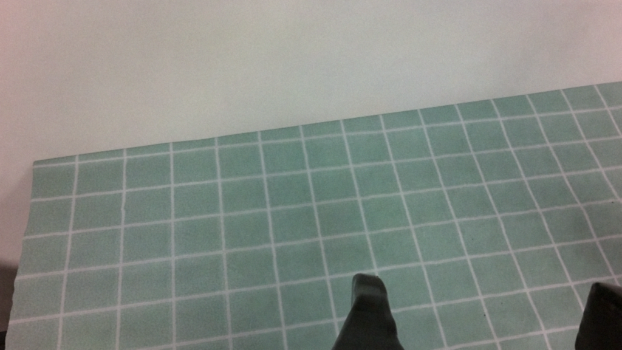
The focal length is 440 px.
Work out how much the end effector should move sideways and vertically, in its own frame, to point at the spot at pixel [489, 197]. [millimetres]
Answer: 152 to the right and 81 down
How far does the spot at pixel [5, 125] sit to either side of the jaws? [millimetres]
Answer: 321 to the left
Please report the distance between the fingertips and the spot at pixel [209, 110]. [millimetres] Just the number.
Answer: 371
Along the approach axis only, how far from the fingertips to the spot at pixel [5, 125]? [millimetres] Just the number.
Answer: 299
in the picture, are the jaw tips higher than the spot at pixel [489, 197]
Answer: no
